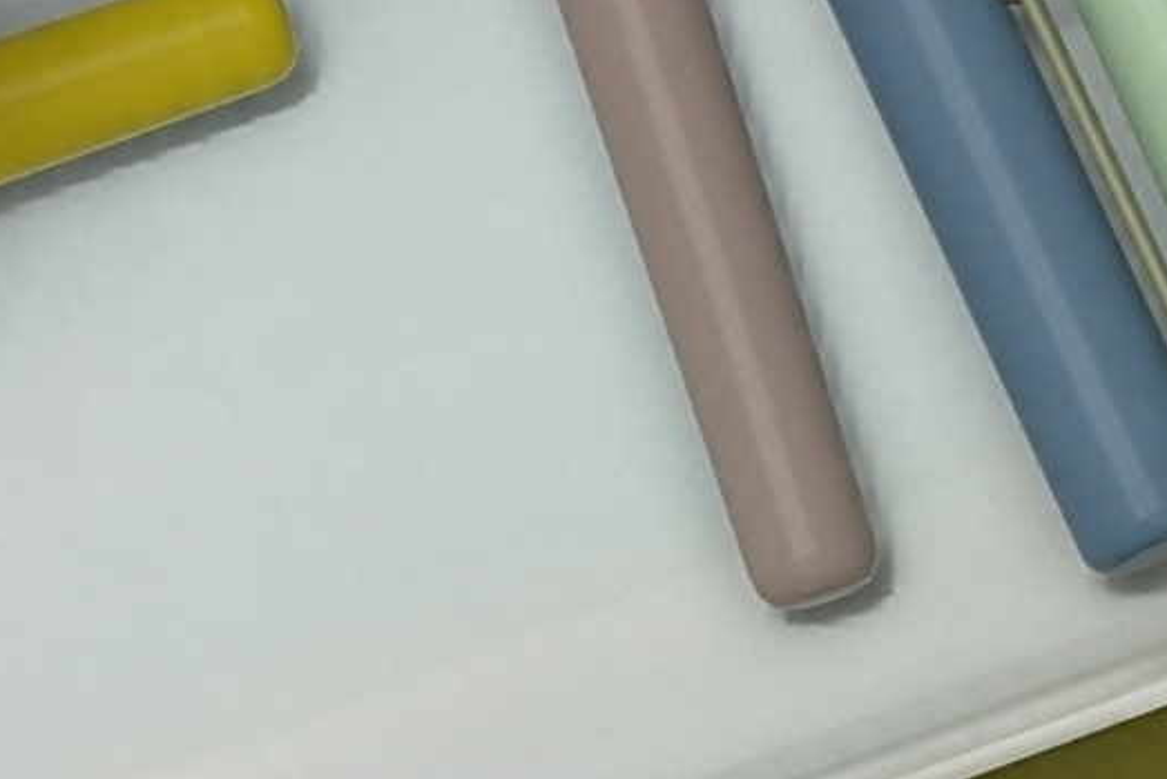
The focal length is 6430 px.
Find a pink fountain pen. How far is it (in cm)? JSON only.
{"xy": [741, 402], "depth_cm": 56.0}
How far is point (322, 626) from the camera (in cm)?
56.9
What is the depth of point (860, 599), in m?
0.569
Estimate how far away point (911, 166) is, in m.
0.566
